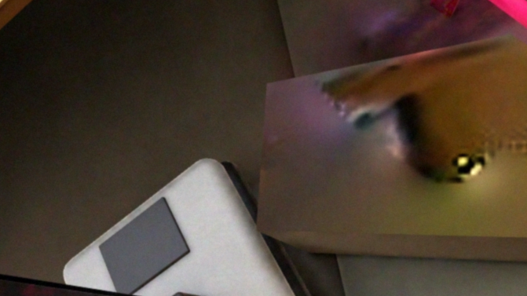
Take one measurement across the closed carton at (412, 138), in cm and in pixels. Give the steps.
Physical span: about 39.7 cm
Endpoints: (407, 256), (416, 53)
Apparent span = sqrt((416 - 407)^2 + (256 - 53)^2) = 203 px
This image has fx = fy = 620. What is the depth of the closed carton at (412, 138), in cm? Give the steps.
Depth = focal length * physical span / apparent span = 620 * 39.7 / 203 = 121.3 cm
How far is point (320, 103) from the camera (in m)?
1.190
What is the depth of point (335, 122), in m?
1.164
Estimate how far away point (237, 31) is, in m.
1.672
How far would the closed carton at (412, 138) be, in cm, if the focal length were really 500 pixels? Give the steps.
Depth = focal length * physical span / apparent span = 500 * 39.7 / 203 = 97.8 cm
